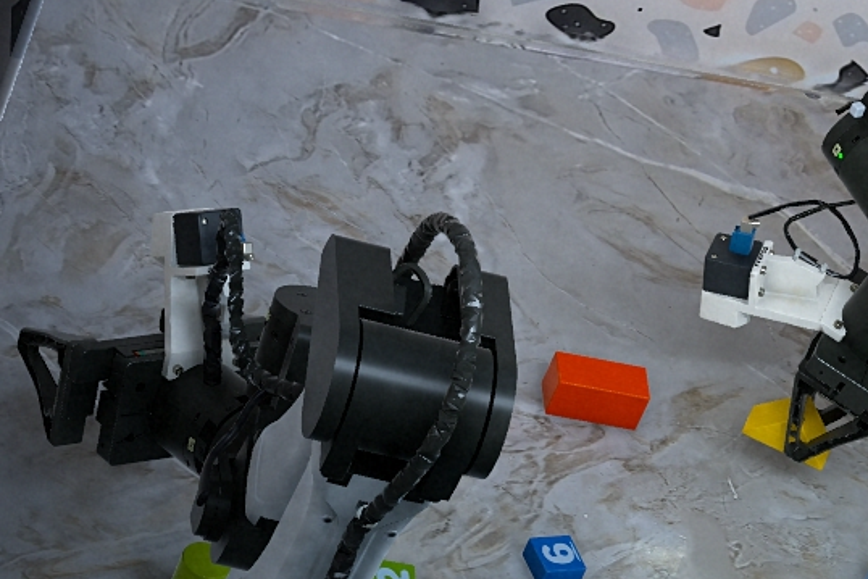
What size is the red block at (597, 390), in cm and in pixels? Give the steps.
True span ≈ 6.7 cm
Opposite edges: (542, 380), (650, 401)
Span in the image = √((650 − 542)² + (401 − 380)²) = 110 px
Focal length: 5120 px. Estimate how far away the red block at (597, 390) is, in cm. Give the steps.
Distance from the camera = focal length × true span / span in the image = 5120 × 6.7 / 110 = 311.9 cm
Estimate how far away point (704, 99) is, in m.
3.409
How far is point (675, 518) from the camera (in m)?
3.089
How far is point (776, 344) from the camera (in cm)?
324.7
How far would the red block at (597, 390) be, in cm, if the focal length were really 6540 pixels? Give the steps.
Distance from the camera = focal length × true span / span in the image = 6540 × 6.7 / 110 = 398.3 cm
